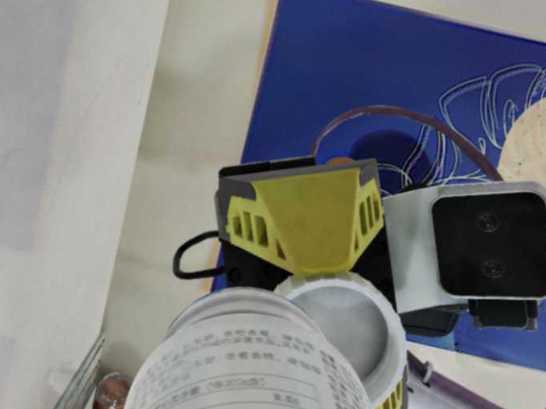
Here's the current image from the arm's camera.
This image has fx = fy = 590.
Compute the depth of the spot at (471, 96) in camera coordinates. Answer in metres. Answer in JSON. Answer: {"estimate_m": 0.768}
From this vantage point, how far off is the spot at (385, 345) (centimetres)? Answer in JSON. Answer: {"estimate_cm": 19.0}
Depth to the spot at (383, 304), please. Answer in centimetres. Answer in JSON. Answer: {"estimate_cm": 17.4}
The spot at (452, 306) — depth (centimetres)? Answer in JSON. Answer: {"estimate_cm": 34.2}
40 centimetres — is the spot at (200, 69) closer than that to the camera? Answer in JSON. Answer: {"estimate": false}
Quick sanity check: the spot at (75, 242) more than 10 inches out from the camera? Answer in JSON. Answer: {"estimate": true}
